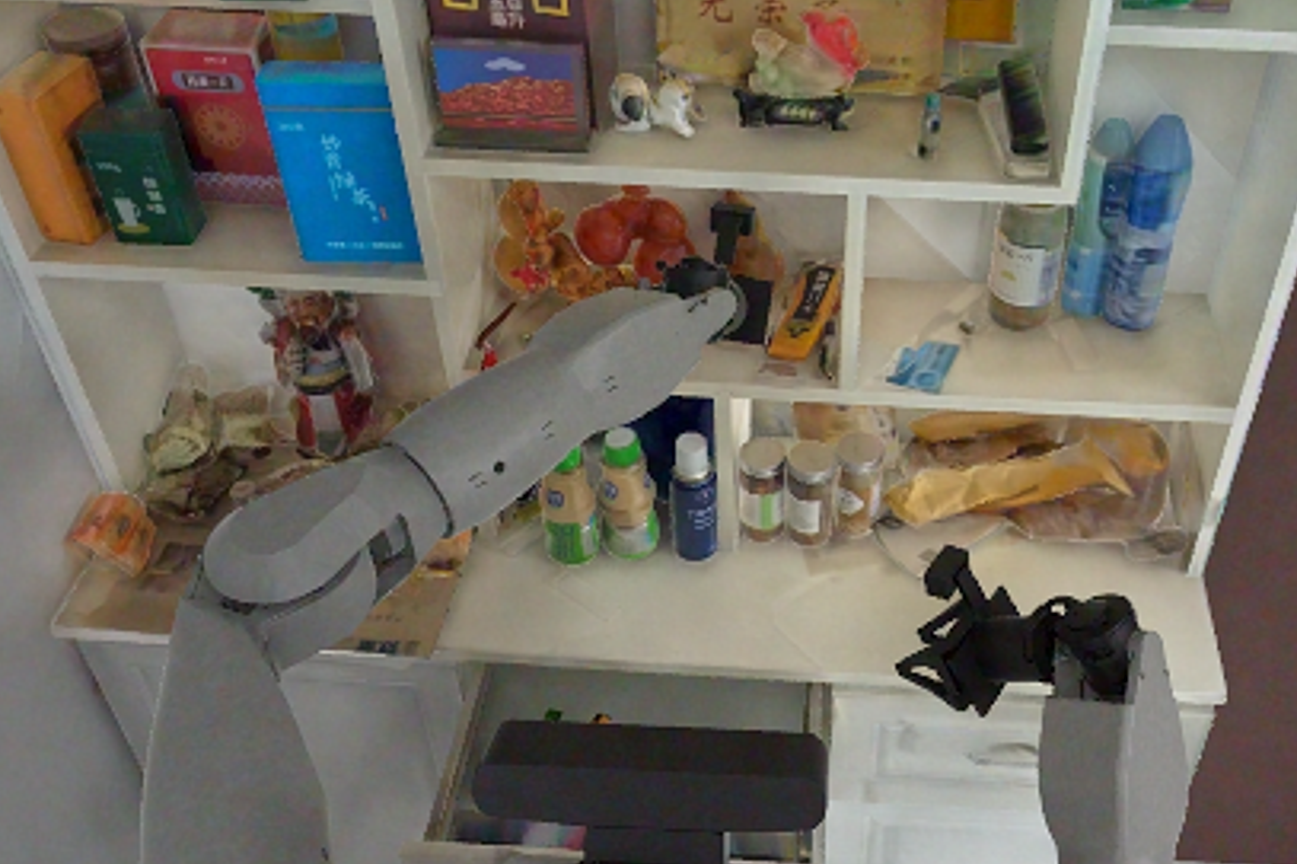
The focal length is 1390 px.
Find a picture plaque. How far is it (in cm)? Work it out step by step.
Position in the image: (549, 106)
Edge pixels: (436, 92), (585, 98)
Span in the image = √((585 − 436)² + (98 − 92)²) = 149 px
Actual span ≈ 13.7 cm
Depth = focal length × actual span / span in the image = 1390 × 13.7 / 149 = 127.8 cm
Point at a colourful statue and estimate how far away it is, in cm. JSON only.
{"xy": [326, 425], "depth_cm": 166.2}
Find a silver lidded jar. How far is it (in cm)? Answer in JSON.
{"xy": [756, 492], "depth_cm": 156.6}
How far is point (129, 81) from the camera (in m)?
1.414
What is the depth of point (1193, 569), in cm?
158.7
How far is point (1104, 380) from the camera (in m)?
1.457
